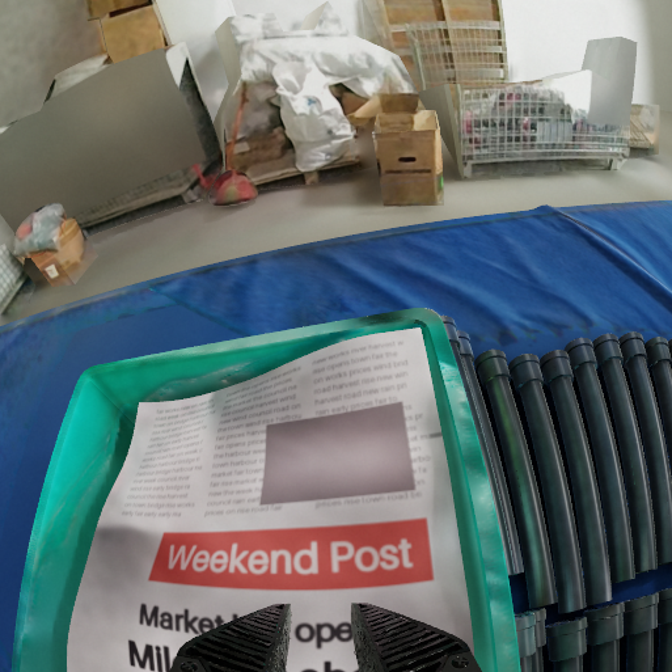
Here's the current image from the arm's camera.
Of the spot at (426, 406) and the spot at (625, 484), the one in front from the camera's view is the spot at (426, 406).
The capped tube @ (638, 464) sits 26.5cm from the camera.
The camera depth at the spot at (570, 535) is 24.6cm.
Seen from the camera, the spot at (88, 499) lies at a depth of 24.8cm.
As the crow flies, the spot at (625, 438) to the capped tube @ (638, 464) is 3.0cm.
Between the spot at (625, 438) and the spot at (189, 625), the lens is nearest to the spot at (189, 625).
